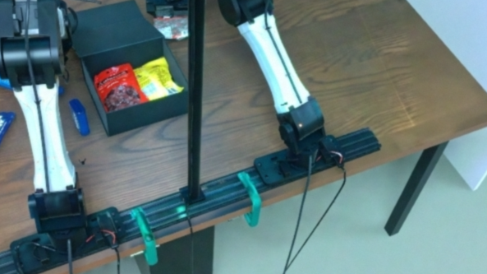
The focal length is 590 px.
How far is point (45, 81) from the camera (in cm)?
90.6
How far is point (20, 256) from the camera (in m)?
1.074
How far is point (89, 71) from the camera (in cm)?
137.2
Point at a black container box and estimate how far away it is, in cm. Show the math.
Location: (98, 34)
Endpoints: (83, 79), (169, 49)
Apparent span = sqrt((169 - 83)^2 + (79 - 49)^2) = 91 px
Physical span: about 20.8 cm
Depth = focal length * physical span / apparent span = 590 * 20.8 / 91 = 134.9 cm
